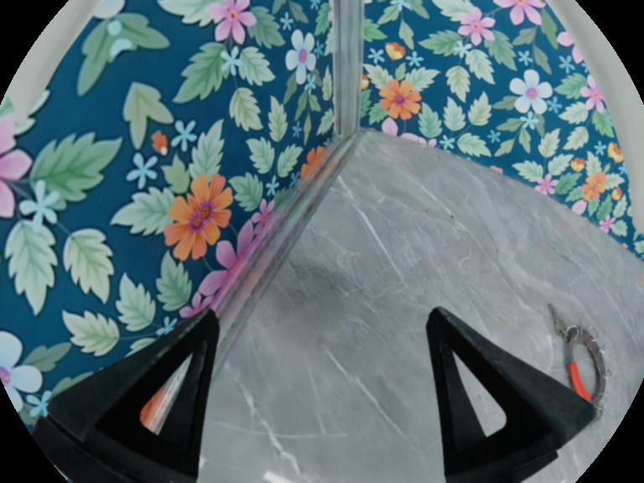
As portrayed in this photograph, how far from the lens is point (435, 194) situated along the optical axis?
13.45 inches

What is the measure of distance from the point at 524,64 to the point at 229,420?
0.649 m

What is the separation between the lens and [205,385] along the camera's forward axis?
0.251 feet

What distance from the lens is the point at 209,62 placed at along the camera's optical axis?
0.166m

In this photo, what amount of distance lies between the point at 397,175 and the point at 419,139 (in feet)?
0.527

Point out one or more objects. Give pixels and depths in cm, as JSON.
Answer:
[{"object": "gray keyring", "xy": [571, 344], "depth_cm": 17.6}]

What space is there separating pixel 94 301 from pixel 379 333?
0.277 metres

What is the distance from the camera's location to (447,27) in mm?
248

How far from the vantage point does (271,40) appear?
0.714 ft

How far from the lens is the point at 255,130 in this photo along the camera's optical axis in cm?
27.3

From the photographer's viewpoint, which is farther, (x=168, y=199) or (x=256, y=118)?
(x=256, y=118)

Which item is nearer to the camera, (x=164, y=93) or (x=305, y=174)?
(x=164, y=93)

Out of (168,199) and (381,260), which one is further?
(381,260)

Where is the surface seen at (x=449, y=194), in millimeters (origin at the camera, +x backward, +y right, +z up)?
(-342, 204, 76)

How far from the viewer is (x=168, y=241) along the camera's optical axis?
210 mm

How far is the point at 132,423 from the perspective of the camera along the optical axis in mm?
35

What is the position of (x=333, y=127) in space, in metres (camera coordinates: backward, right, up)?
(-0.487, 0.025, 0.251)

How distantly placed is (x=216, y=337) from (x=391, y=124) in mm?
502
